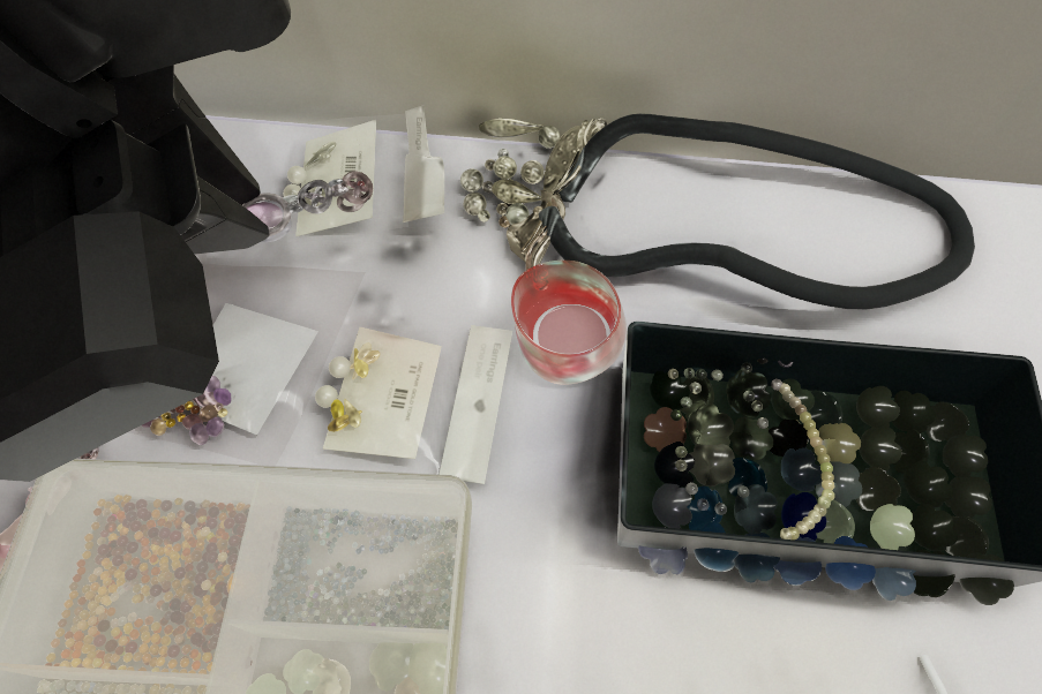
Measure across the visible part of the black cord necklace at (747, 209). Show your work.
Physical size ≈ 21.8 cm
Opposite edges: (461, 174), (973, 238)
Size in pixels = sqrt((973 - 461)^2 + (238 - 174)^2) = 516 px
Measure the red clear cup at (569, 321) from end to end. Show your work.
Physical size ≈ 4.7 cm
Opposite edges: (556, 260), (583, 381)
Size in pixels = sqrt((583 - 556)^2 + (381 - 260)^2) = 124 px
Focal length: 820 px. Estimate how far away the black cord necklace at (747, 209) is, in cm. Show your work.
Distance = focal length * physical size / size in pixels = 820 * 21.8 / 516 = 34.6 cm
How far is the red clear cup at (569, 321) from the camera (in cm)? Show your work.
Distance = focal length * physical size / size in pixels = 820 * 4.7 / 124 = 31.1 cm
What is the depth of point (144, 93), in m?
0.24
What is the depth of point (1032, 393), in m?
0.28
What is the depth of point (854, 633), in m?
0.27
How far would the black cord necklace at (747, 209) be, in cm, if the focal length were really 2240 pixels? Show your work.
Distance = focal length * physical size / size in pixels = 2240 * 21.8 / 516 = 94.6 cm
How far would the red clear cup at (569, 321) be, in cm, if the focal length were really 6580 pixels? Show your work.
Distance = focal length * physical size / size in pixels = 6580 * 4.7 / 124 = 249.4 cm
